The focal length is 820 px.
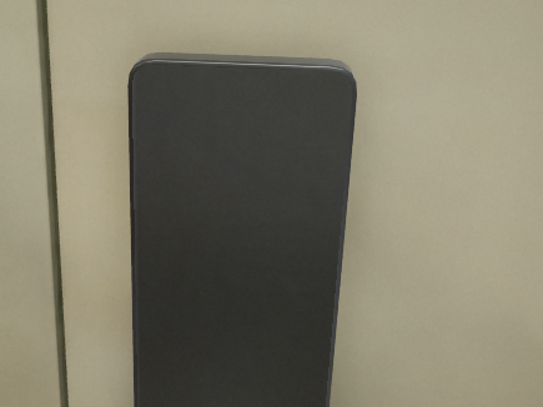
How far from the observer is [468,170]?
147 millimetres

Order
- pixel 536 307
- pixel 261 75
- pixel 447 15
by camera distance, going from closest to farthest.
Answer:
pixel 261 75, pixel 447 15, pixel 536 307

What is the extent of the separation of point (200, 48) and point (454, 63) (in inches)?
1.70

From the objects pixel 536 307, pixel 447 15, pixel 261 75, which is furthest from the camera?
pixel 536 307

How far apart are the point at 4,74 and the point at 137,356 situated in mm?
56

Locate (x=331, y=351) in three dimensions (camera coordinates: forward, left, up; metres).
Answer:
(0.121, -0.009, -0.022)

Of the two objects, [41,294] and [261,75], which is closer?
[261,75]

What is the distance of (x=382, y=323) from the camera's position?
0.159 meters

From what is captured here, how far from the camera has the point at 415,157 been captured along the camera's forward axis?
146mm

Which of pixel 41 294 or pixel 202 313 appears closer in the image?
pixel 202 313

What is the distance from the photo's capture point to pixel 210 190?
11.1cm

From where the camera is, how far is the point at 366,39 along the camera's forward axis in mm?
138

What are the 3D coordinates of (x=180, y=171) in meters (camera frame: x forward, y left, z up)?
(0.110, 0.012, 0.004)

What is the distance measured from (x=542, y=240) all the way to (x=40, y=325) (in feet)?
0.318

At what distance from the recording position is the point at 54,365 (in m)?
0.163

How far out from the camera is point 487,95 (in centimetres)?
14.1

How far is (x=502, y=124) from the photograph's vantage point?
14.3cm

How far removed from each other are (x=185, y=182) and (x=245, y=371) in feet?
0.102

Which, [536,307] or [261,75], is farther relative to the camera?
[536,307]

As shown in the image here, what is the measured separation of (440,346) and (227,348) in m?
0.056

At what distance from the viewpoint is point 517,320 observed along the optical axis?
15.8cm

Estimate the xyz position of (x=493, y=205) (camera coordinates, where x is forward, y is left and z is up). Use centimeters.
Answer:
(14.9, -4.0, 0.0)

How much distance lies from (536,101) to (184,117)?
0.218 feet
